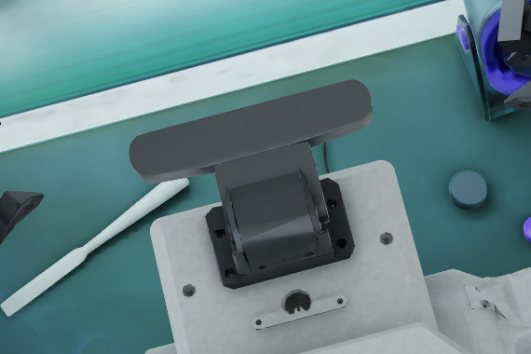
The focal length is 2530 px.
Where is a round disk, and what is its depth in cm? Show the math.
Position in the image: (469, 197)
Opposite edges: (468, 170), (468, 209)
Size in the image = 209 - 170 = 39 px
Real size ≈ 4.0 cm
Distance = focal length × real size / size in the image = 2530 × 4.0 / 39 = 259.5 cm
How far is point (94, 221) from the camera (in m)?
2.62
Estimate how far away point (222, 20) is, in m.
2.72
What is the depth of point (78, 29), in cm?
273.2
